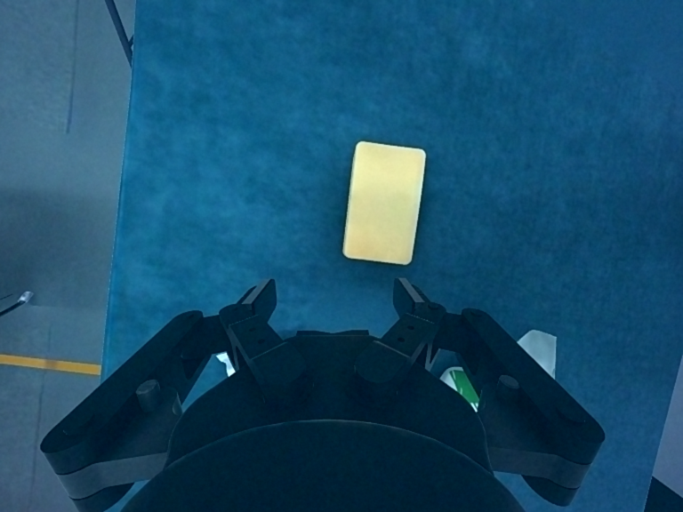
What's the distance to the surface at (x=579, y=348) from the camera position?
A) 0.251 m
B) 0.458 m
A)

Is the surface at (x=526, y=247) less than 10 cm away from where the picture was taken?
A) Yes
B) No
B)

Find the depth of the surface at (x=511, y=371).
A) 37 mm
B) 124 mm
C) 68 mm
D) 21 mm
C)

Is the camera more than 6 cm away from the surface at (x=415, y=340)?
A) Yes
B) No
A)

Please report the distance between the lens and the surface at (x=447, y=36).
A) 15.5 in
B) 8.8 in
B)

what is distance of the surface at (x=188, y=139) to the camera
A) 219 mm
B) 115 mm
A)

